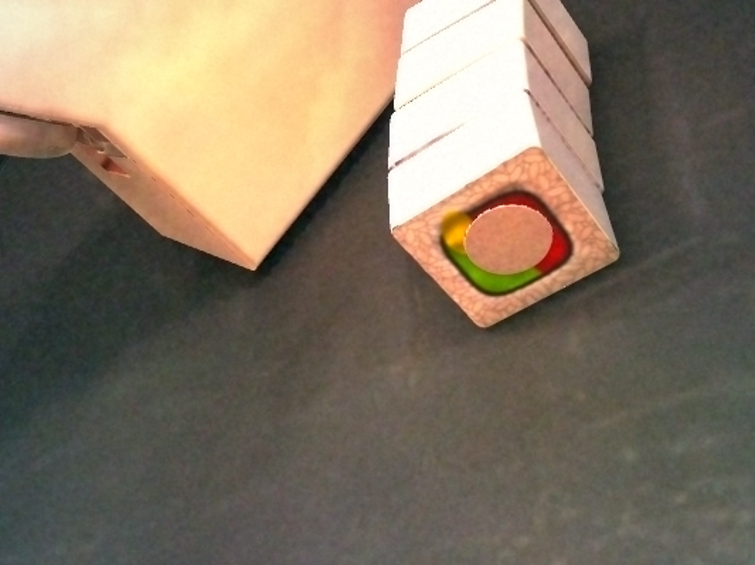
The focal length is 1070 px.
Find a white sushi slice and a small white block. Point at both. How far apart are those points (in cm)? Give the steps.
White sushi slice: pixel (476, 89), depth ≈ 23.8 cm
Small white block: pixel (507, 191), depth ≈ 21.8 cm
Gap in the image plane ≈ 2.5 cm
Depth gap = 23.8 − 21.8 = 2.0 cm
Distance = √(gap in the image plane² + depth gap²) = √(2.5² + 2.0²) = 3.2 cm
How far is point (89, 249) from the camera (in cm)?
42.2
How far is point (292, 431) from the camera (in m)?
0.265
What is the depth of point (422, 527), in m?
0.217
